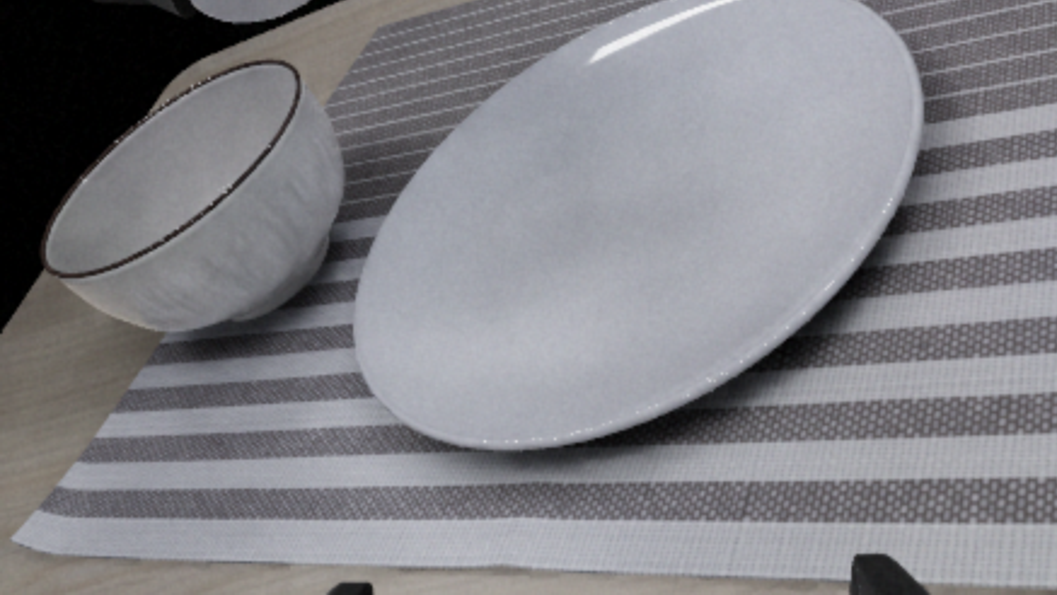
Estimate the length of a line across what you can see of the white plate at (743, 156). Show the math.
Real span ≈ 19.7 cm
Opposite edges: (374, 393), (902, 41)
Apparent span = sqrt((902 - 374)^2 + (393 - 41)^2) = 635 px
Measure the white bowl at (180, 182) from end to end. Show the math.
Real span ≈ 10.5 cm
Opposite edges: (82, 297), (333, 130)
Apparent span = sqrt((333 - 82)^2 + (297 - 130)^2) = 301 px
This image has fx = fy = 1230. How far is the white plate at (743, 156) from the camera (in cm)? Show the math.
Depth = focal length * real span / apparent span = 1230 * 19.7 / 635 = 38.2 cm
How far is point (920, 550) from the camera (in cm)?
26.8
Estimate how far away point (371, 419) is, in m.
0.395
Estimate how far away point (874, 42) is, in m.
0.390
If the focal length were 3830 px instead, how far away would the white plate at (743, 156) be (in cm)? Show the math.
Depth = focal length * real span / apparent span = 3830 * 19.7 / 635 = 118.8 cm
